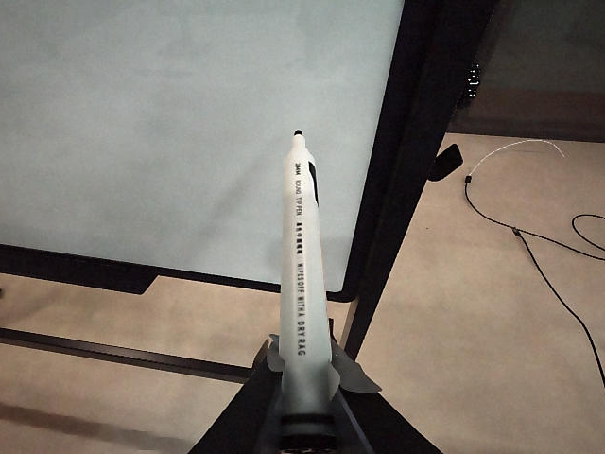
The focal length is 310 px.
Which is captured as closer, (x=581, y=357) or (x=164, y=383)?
(x=164, y=383)

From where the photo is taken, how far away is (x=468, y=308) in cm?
108.0

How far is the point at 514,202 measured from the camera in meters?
1.486

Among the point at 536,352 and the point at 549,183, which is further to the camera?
the point at 549,183

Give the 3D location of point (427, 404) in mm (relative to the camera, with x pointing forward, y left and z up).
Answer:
(865, -344, -490)

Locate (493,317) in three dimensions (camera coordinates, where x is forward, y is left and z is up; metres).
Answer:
(1.060, -0.640, -0.303)

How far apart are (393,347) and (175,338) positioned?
0.695 metres

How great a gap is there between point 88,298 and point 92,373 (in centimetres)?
28.7

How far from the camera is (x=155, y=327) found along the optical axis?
997 millimetres

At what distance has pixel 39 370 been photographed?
89.1cm

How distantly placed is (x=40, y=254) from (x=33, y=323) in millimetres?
902

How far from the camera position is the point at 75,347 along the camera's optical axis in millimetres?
622

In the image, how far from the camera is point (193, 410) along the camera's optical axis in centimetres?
83.1

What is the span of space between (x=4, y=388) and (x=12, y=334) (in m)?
0.394

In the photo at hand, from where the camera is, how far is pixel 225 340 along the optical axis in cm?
97.5

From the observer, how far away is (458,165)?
201 millimetres

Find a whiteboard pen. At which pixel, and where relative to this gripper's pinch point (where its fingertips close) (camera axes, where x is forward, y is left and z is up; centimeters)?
[298, 248], offset (0.7, 0.2, 3.5)

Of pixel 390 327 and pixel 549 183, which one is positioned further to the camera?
pixel 549 183
